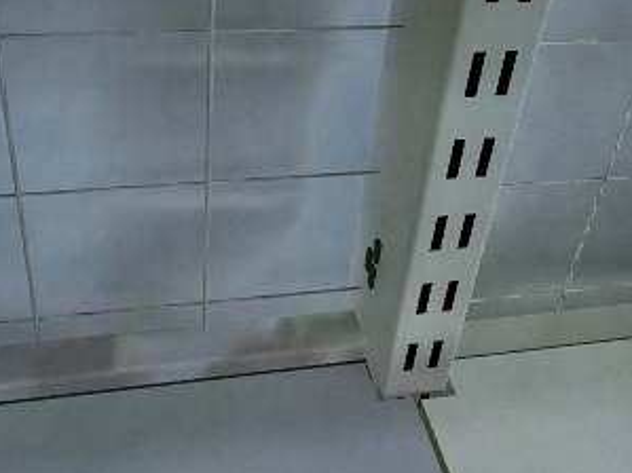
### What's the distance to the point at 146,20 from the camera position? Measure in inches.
~13.2 inches

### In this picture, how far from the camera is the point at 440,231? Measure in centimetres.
~33.4 centimetres

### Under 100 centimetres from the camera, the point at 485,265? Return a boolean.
true

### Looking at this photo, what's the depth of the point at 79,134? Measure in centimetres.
~36.0 centimetres

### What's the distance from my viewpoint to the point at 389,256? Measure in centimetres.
~36.1 centimetres

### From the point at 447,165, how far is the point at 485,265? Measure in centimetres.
~15.9 centimetres

